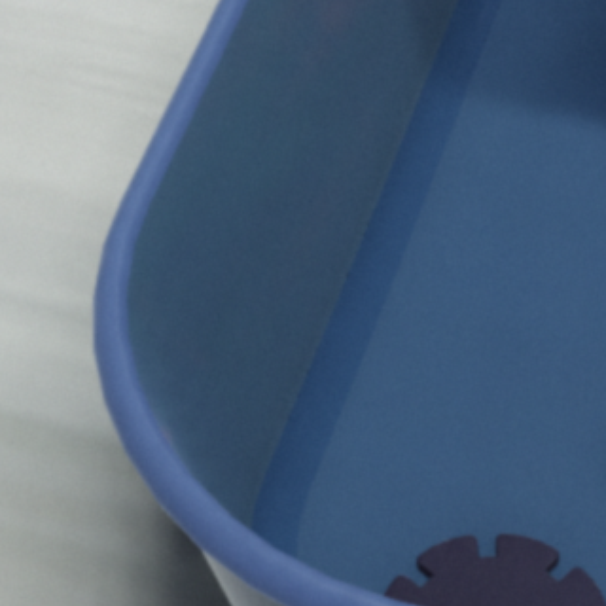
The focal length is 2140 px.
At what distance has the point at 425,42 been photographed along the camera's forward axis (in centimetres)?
35.9

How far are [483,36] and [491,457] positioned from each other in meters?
0.086

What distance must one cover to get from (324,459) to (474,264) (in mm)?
43

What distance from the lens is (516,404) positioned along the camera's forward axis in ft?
1.060

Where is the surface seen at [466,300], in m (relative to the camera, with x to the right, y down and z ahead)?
(0.026, 0.000, 0.336)

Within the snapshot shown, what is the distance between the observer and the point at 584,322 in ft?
1.087

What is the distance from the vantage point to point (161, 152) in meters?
0.271

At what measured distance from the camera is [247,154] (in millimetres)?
294

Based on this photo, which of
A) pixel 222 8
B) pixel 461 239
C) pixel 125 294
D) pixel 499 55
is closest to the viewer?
pixel 125 294

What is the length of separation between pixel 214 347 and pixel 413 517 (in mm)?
43

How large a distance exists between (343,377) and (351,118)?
0.040 m

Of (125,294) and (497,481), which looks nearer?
(125,294)

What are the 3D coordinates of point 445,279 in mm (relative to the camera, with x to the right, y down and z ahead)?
(23, -4, 339)

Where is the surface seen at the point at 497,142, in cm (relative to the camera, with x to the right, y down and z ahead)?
(3.2, -2.6, 35.5)

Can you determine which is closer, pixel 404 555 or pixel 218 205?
pixel 218 205

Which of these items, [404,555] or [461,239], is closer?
[404,555]

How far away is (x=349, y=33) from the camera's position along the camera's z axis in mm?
325

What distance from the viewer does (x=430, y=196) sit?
34.9 cm

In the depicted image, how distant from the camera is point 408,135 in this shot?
35.4 cm

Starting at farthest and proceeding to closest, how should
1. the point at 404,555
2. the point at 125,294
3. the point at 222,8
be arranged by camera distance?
the point at 404,555
the point at 222,8
the point at 125,294

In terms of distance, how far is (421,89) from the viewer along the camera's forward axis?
0.359 m

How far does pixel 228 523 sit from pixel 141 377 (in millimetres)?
26
